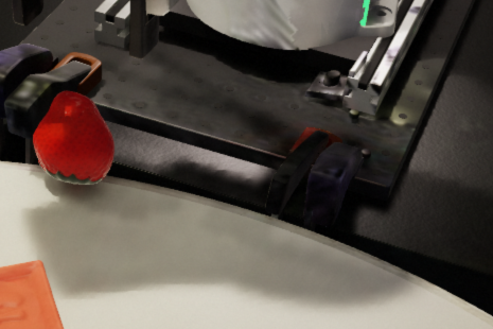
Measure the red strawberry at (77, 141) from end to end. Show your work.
Real size ~ 4.6 cm
Endpoints: (55, 179), (97, 108)
Size in pixels = sqrt((97 - 55)**2 + (179 - 108)**2) = 82 px
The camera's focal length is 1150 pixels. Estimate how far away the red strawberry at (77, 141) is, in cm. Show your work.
Depth = focal length * real size / size in pixels = 1150 * 4.6 / 82 = 64.5 cm
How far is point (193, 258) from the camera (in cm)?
62.1
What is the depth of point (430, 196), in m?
0.80
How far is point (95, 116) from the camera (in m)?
0.63
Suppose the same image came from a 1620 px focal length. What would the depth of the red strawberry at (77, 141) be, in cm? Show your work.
Depth = focal length * real size / size in pixels = 1620 * 4.6 / 82 = 90.9 cm
